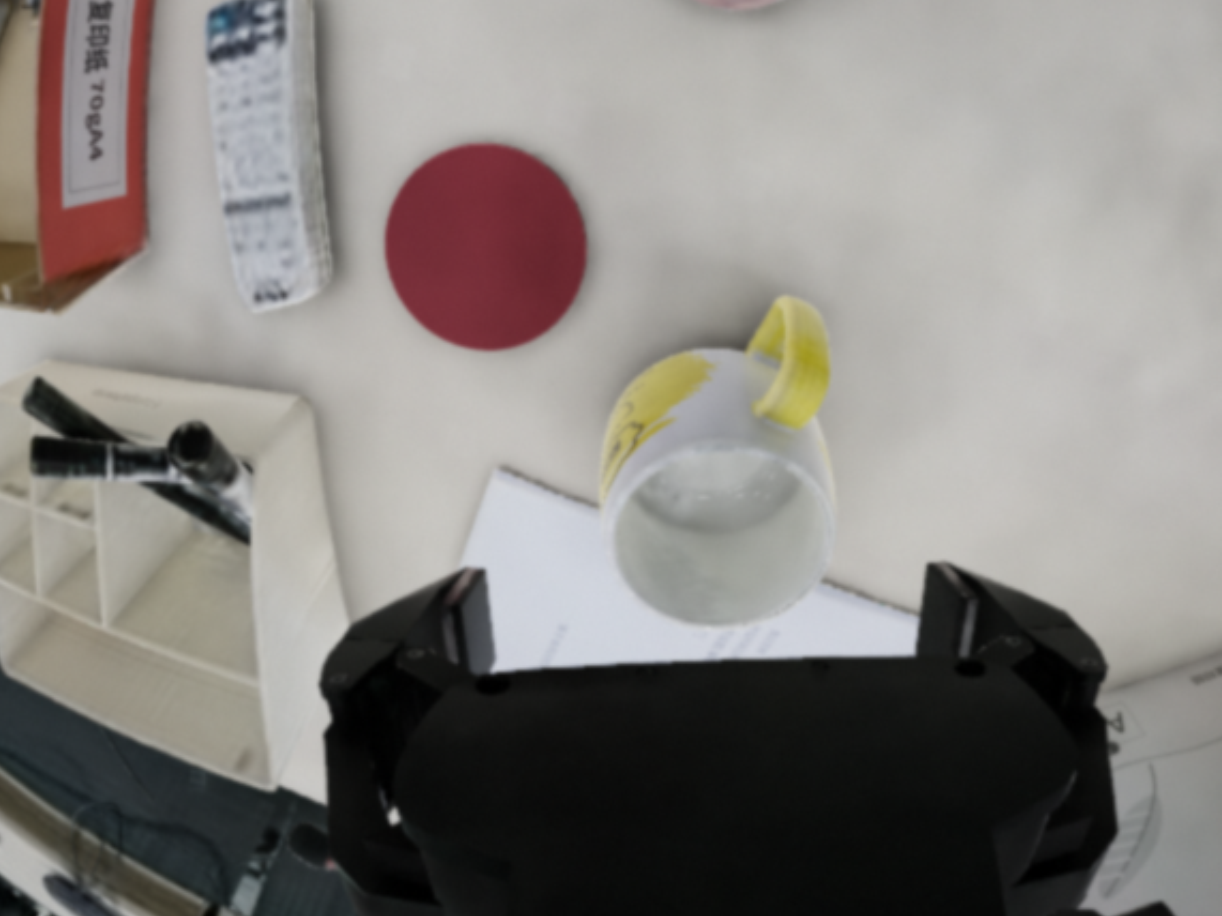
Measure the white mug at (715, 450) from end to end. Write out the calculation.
Actual size: about 11.0 cm
Edges: (711, 349), (723, 630)
Size in pixels = sqrt((723 - 711)^2 + (630 - 349)^2) = 281 px
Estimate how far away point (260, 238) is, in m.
0.249
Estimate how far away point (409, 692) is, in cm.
10.9
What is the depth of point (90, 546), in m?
0.291
